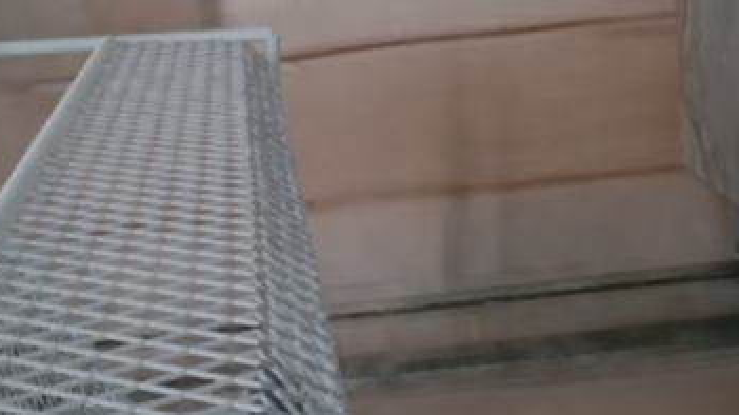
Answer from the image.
Distance of the surface at 462,1 from camera < 0.6m? Reply YES or NO. YES.
I want to know how far the surface at 548,167 is from the camera. No need to be exact. Answer in a sentence. The depth of the surface at 548,167 is 0.45m.
How far is the surface at 462,1 from the surface at 371,95? No need to be exact. Answer in a sentence. As the crow flies, the surface at 462,1 to the surface at 371,95 is 0.04m.
Give the depth of the surface at 683,15 relative to the camera. No need to be exact. Answer in a sentence. From the lens, the surface at 683,15 is about 0.42m away.
